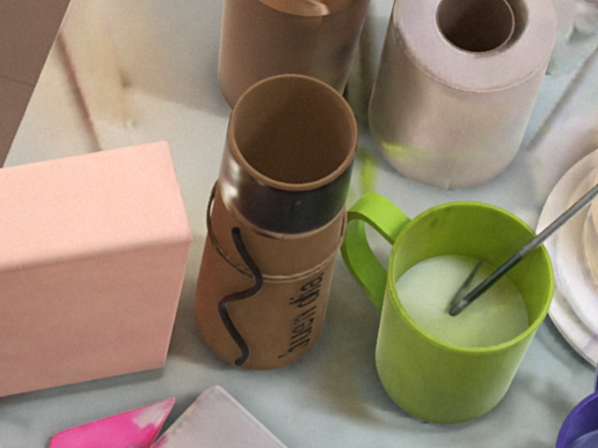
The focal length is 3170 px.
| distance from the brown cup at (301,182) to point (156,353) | 0.12 m |
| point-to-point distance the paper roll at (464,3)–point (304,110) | 0.16 m |
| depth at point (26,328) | 1.56 m |
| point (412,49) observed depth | 1.63 m |
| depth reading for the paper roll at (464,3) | 1.67 m |
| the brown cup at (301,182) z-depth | 1.61 m |
